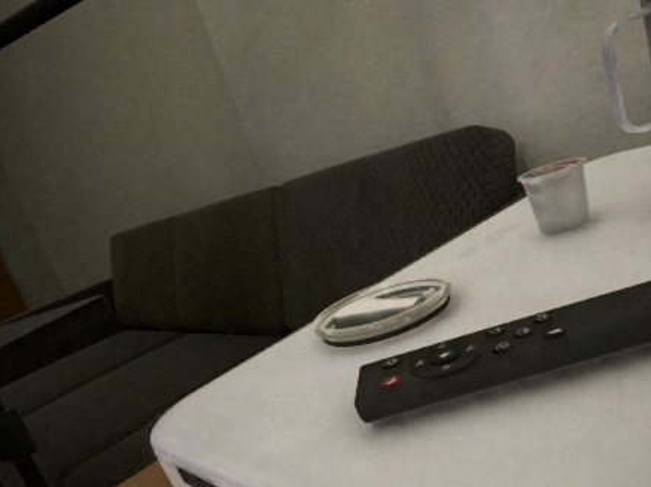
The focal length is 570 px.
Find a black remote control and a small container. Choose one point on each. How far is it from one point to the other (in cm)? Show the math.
Black remote control: at (593, 331), depth ≈ 21.2 cm
Small container: at (548, 188), depth ≈ 40.2 cm
Difference in the image plane ≈ 9.9 cm
Depth difference = 40.2 − 21.2 = 19.0 cm
Total distance = √(difference in the image plane² + depth difference²) = √(9.9² + 19.0²) = 21.4 cm
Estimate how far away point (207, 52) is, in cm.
147.4
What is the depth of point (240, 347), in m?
1.34
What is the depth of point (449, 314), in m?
0.33
